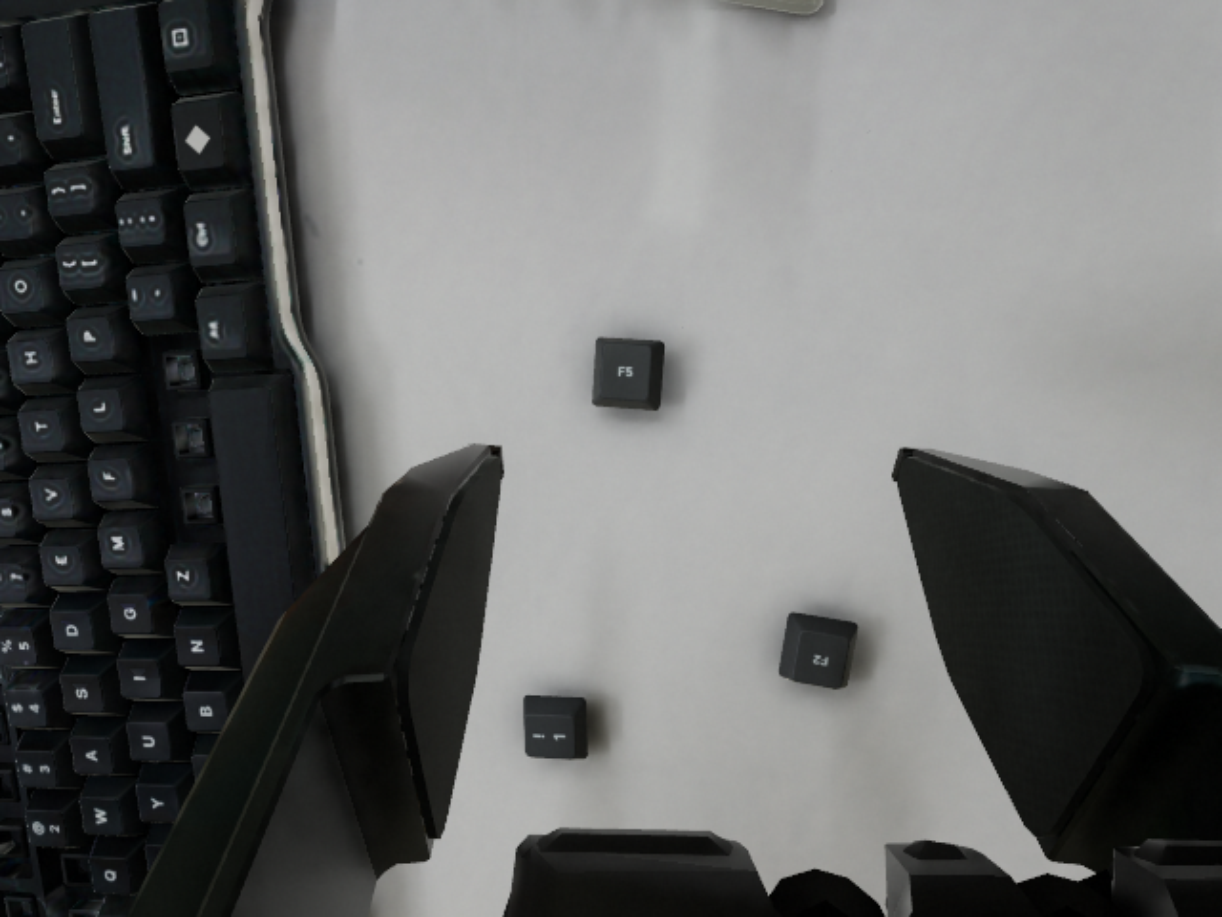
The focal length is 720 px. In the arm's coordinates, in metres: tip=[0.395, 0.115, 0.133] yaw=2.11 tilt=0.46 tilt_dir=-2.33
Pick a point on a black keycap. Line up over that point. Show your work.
Black keycap: pixel (566, 740)
Going straight down, the gripper lands at: (710, 418)
Gap right in the image ≈ -0.037 m
Gap up in the image ≈ -0.090 m
Image right, in the arm's axes = (cos(yaw), sin(yaw)) = (cos(2.11), sin(2.11)) = (-0.513, 0.858)
Image up, in the arm's axes = (-sin(yaw), cos(yaw)) = (-0.858, -0.513)
Move = gap right × image right + gap up × image up = -0.037 × (-0.513, 0.858) + (-0.090) × (-0.858, -0.513) = (0.096, 0.014) m
New position = tip + move = (0.395, 0.115) + (0.096, 0.014) = (0.491, 0.129) m
Length of the move = √(0.096² + 0.014²) = 0.097 m
Lined up before the move (within 0.02 m)? 0.097 ≥ 0.02, so no
